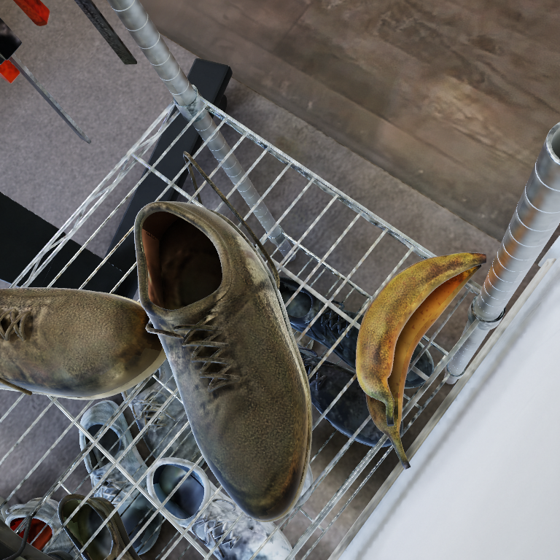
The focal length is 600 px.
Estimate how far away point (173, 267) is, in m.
0.557
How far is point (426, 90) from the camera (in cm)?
123.3
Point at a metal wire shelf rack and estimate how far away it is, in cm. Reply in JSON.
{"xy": [140, 25], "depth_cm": 52.0}
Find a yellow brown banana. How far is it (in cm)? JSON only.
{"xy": [380, 332], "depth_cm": 48.4}
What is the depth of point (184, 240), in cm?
56.1
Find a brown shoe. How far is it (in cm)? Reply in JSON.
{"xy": [211, 339], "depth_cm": 47.3}
